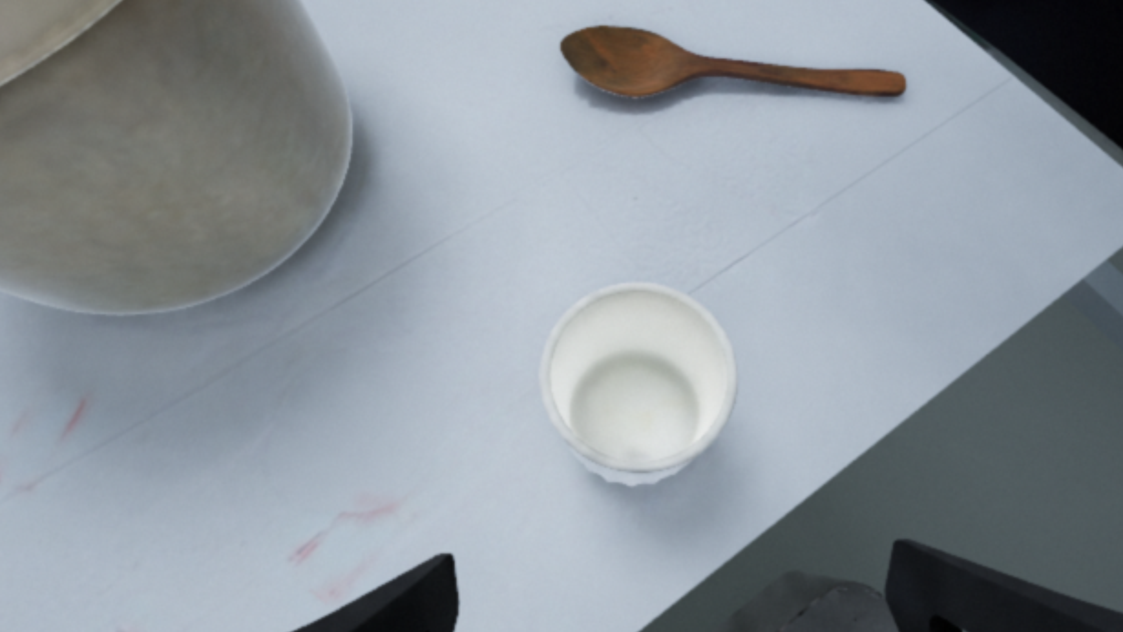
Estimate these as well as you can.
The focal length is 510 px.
Could you tell me whether the small white ribbed cup would fit into a gap 4 cm wide? no
Which lies at the greater depth: the small white ribbed cup or the brown wooden spoon? Reply in plain English. Seen from the camera, of the small white ribbed cup and the brown wooden spoon the further one is the brown wooden spoon.
How far is the brown wooden spoon at (608, 68) to the small white ribbed cup at (678, 380)? Reply in plain English. As the crow flies, the brown wooden spoon at (608, 68) to the small white ribbed cup at (678, 380) is 18.2 cm.
